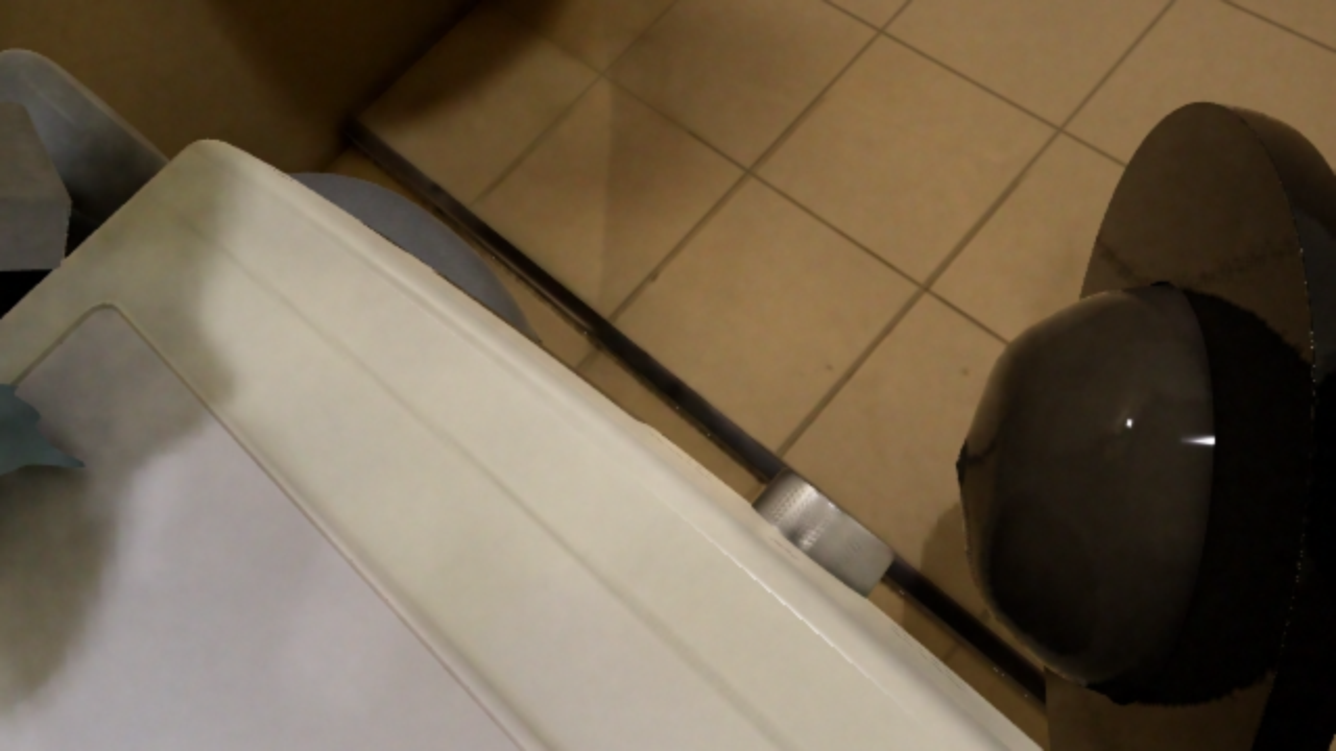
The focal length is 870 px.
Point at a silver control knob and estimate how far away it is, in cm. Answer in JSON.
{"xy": [790, 514], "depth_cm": 30.5}
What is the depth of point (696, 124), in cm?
128.3
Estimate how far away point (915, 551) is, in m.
1.017
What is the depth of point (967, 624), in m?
0.976
